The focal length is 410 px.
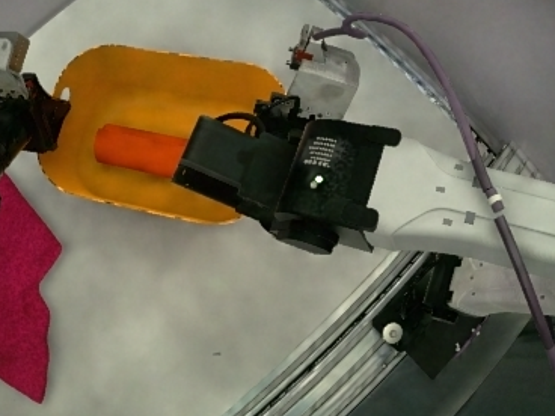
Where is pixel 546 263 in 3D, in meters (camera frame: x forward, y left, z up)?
(0.189, -0.148, -0.030)

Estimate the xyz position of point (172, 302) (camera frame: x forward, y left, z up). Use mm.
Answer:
(554, 147, -134)

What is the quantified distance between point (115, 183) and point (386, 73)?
0.476m

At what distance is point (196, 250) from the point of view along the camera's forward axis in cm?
57.0

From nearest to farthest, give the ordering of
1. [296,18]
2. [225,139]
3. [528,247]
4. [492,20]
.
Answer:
[528,247], [225,139], [492,20], [296,18]

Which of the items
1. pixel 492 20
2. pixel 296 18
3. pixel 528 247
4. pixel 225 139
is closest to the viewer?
pixel 528 247

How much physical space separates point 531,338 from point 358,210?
584 mm

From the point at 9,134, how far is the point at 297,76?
12.06 inches

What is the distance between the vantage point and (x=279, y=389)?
0.557 meters

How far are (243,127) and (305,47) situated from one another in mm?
273

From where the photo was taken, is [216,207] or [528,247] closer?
[528,247]

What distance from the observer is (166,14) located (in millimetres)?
639

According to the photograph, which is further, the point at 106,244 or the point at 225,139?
the point at 106,244

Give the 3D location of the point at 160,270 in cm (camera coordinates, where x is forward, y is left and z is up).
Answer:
(56.0, 16.6, -8.9)

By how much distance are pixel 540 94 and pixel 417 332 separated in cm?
41.6

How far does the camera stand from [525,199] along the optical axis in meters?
0.195

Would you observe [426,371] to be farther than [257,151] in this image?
Yes

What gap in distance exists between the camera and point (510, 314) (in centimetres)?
59.5

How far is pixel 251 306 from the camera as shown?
56.3cm

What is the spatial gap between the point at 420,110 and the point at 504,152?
0.583ft

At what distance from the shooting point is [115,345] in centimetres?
53.4

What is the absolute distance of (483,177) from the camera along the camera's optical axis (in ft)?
0.661

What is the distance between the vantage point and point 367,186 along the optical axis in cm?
23.0
